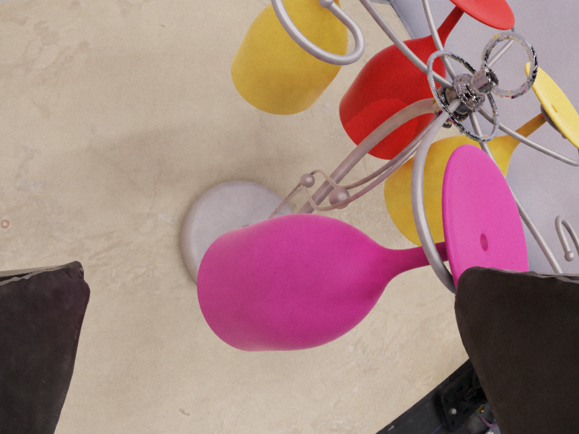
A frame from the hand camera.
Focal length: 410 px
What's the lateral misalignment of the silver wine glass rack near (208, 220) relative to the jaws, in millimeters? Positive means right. -51
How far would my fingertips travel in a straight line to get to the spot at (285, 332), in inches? 4.8
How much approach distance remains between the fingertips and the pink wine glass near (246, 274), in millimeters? 81
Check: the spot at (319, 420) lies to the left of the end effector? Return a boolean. false
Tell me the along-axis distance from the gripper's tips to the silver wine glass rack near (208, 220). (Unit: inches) 11.0
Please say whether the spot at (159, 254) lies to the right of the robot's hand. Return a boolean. false
